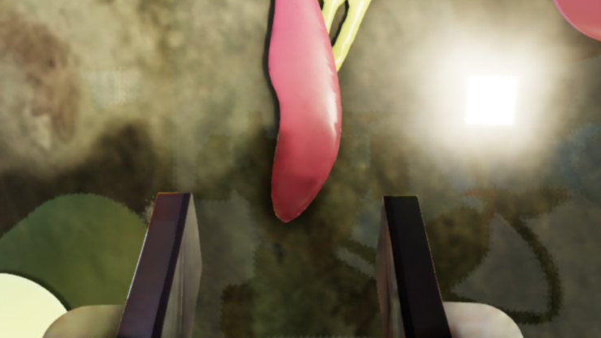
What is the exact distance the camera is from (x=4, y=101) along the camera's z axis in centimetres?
20.8

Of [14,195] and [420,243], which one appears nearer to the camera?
[420,243]

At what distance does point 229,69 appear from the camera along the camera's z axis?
20.5 centimetres

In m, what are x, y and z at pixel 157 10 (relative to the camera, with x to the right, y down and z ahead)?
(-0.047, -0.053, 0.202)

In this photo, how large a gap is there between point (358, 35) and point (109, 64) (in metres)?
0.084

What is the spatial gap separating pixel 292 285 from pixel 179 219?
0.114 meters

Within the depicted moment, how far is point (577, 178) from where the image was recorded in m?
0.211

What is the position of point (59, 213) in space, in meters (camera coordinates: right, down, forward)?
(-0.086, 0.016, 0.215)

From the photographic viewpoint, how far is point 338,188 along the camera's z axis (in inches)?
8.37

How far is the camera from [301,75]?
0.196 metres

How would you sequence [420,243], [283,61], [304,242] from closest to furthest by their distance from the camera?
[420,243] → [283,61] → [304,242]

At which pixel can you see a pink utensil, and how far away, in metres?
[305, 111], 0.198 metres

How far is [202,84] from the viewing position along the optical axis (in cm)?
20.6

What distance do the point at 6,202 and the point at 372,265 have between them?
0.132 meters

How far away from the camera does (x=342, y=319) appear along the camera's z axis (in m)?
0.221

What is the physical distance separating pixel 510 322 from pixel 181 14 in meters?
0.150

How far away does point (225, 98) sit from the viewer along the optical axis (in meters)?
0.207

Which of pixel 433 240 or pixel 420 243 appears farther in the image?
pixel 433 240
